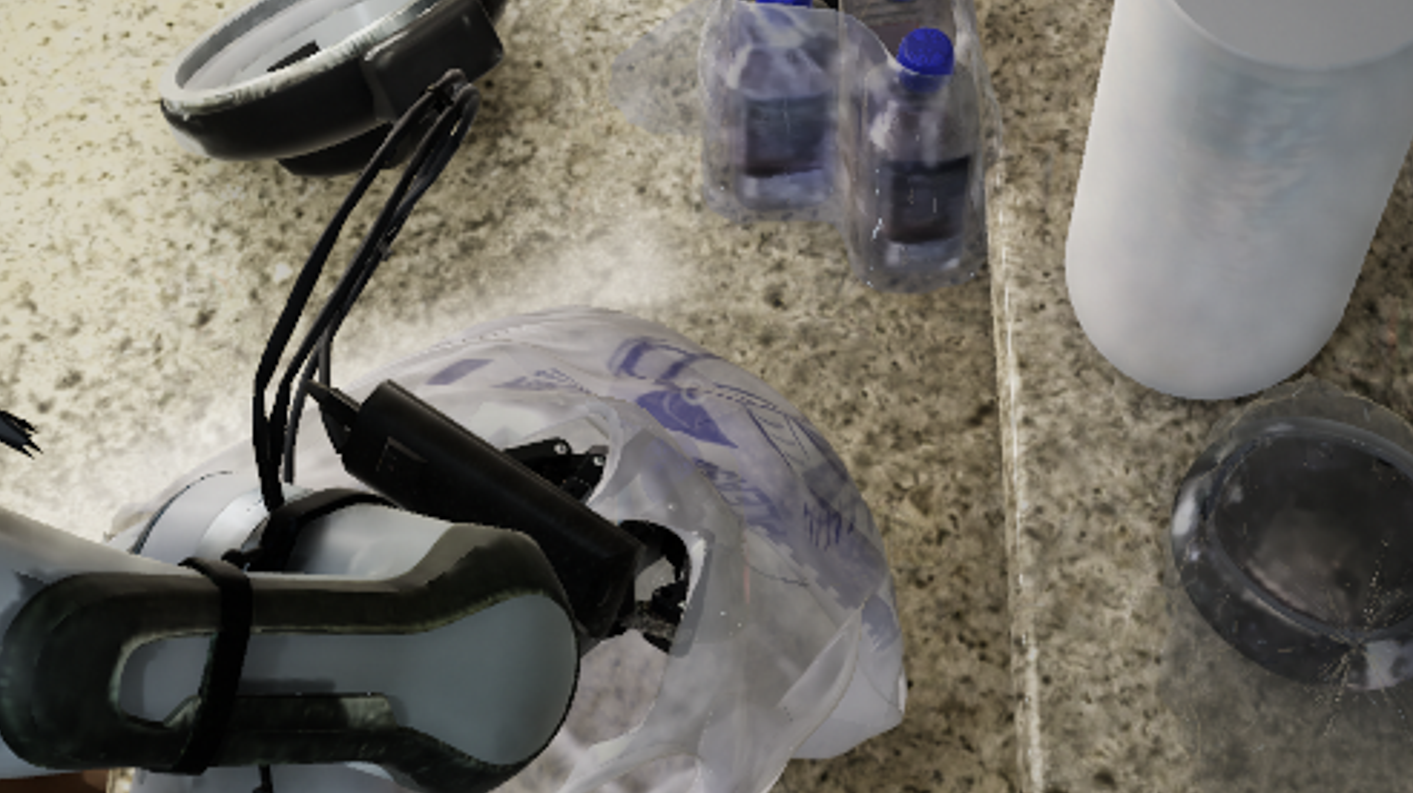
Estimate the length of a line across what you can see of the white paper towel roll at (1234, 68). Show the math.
True span ≈ 14.6 cm
Edges: (1111, 20), (1412, 139)
Apparent span = √((1412 − 1111)² + (139 − 20)²) = 324 px
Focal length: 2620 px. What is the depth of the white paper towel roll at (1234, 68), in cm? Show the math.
Depth = focal length × true span ÷ apparent span = 2620 × 14.6 ÷ 324 = 118.1 cm
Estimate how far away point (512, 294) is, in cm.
152.5
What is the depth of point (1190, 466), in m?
1.309
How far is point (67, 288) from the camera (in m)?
1.539
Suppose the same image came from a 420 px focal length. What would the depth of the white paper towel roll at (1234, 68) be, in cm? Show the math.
Depth = focal length × true span ÷ apparent span = 420 × 14.6 ÷ 324 = 18.9 cm
